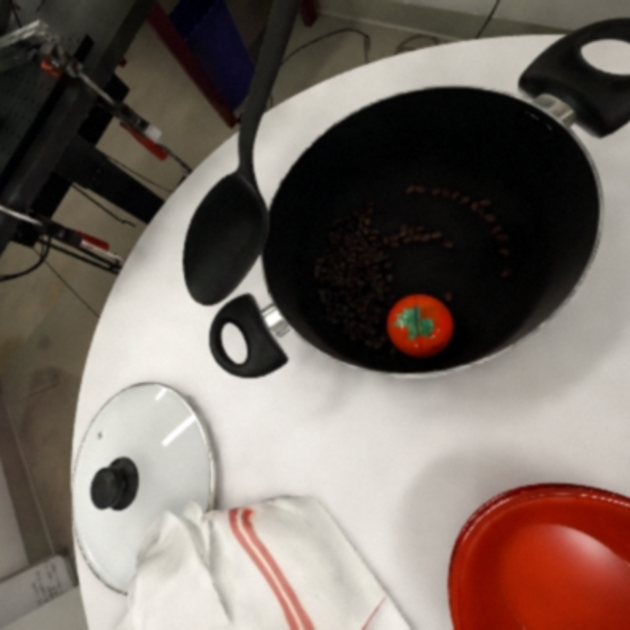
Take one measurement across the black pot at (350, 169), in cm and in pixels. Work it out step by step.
Actual size ≈ 24.5 cm
Opposite edges: (404, 91), (498, 355)
Apparent size = sqrt((498 - 404)^2 + (355 - 91)^2) = 280 px
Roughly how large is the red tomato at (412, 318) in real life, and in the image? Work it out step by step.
Actual size ≈ 5.6 cm
Opposite edges: (397, 302), (442, 348)
Apparent size = sqrt((442 - 397)^2 + (348 - 302)^2) = 64 px
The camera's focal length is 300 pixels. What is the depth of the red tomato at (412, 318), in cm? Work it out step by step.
Distance from the camera = focal length * actual size / apparent size = 300 * 5.6 / 64 = 26.2 cm
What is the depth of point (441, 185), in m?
0.326
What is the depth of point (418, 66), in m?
0.383
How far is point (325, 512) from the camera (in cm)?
29.8
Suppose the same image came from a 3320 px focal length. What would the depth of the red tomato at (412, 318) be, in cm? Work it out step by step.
Distance from the camera = focal length * actual size / apparent size = 3320 * 5.6 / 64 = 290.5 cm
